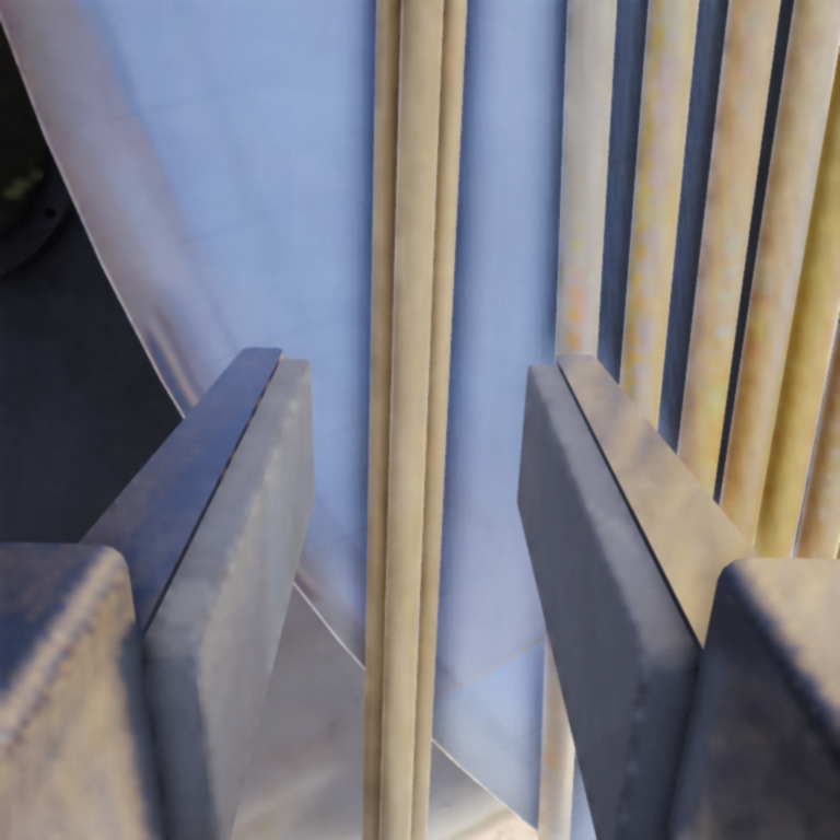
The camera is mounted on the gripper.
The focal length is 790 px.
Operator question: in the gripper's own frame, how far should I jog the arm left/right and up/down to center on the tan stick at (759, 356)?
7.8 cm to the right, then 2.1 cm down.
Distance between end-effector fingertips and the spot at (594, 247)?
9.8 cm.
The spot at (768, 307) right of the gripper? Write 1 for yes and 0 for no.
1
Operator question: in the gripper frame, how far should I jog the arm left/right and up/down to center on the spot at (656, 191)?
5.0 cm to the right, then 1.5 cm up.
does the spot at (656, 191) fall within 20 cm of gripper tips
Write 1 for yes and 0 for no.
1
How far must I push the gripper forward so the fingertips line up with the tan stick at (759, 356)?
9.0 cm.
